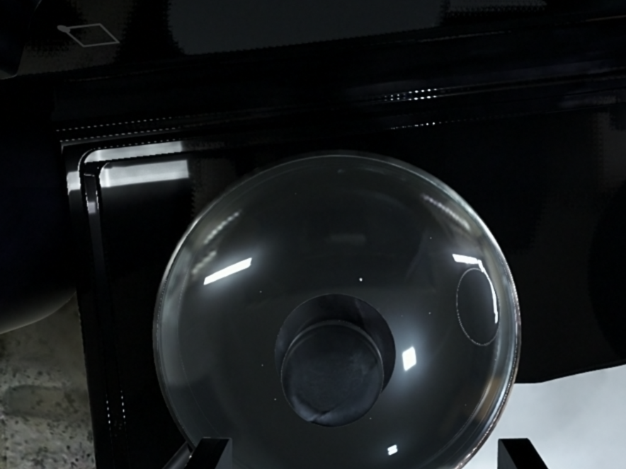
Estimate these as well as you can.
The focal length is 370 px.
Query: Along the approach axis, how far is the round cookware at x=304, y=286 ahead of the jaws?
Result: Around 7.0 centimetres
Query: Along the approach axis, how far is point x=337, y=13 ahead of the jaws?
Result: Around 2.6 centimetres
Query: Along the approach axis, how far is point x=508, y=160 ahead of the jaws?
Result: Around 19.3 centimetres
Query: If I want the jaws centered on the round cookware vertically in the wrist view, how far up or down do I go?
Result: 2.8 centimetres up
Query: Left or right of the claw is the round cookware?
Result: Left
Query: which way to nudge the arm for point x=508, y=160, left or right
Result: Right
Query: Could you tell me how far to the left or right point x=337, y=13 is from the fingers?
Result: 0.9 centimetres to the left
